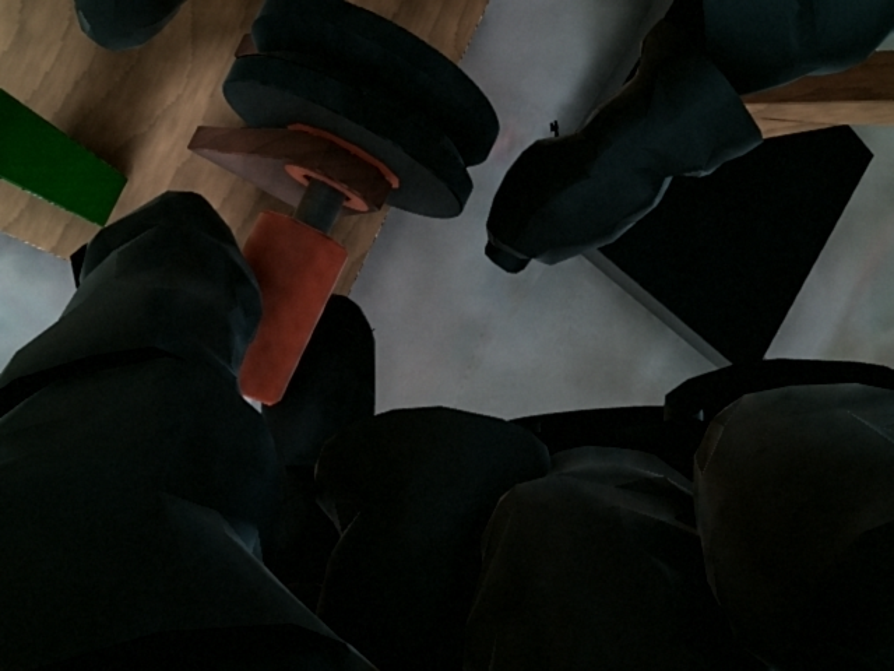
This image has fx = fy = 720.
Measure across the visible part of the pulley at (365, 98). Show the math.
Physical span ≈ 3.8 cm
Edge pixels: (251, 33), (479, 164)
Span in pixels = √((479 - 251)² + (164 - 33)²) = 263 px
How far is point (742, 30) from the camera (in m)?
0.099
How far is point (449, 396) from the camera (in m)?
0.175
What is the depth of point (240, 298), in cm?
8.5
